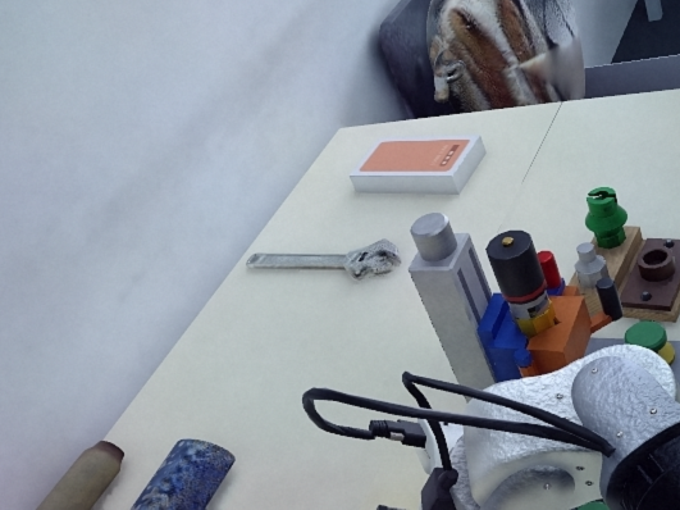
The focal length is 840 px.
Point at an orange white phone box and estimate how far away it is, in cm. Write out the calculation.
Location: (452, 156)
Endpoints: (355, 167), (478, 164)
Size in pixels = √((478 − 355)² + (167 − 164)²) = 123 px
Actual size ≈ 18.8 cm
Distance from the camera = focal length × actual size ÷ size in pixels = 840 × 18.8 ÷ 123 = 128.4 cm
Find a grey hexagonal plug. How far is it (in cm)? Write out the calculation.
Location: (592, 268)
Endpoints: (575, 270), (604, 260)
Size in pixels = √((604 − 575)² + (270 − 260)²) = 31 px
Actual size ≈ 3.0 cm
Distance from the camera = focal length × actual size ÷ size in pixels = 840 × 3.0 ÷ 31 = 81.3 cm
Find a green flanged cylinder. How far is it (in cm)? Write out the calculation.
Location: (606, 218)
Endpoints: (604, 248), (608, 187)
Size in pixels = √((608 − 604)² + (248 − 187)²) = 61 px
Actual size ≈ 6.6 cm
Distance from the camera = focal length × actual size ÷ size in pixels = 840 × 6.6 ÷ 61 = 90.9 cm
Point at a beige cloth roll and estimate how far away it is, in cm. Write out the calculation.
Location: (83, 496)
Endpoints: (68, 470), (100, 497)
Size in pixels = √((100 − 68)² + (497 − 470)²) = 42 px
Actual size ≈ 4.9 cm
Distance from the camera = focal length × actual size ÷ size in pixels = 840 × 4.9 ÷ 42 = 98.0 cm
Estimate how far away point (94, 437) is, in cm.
102.3
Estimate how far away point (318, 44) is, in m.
1.436
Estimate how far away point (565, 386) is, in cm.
40.4
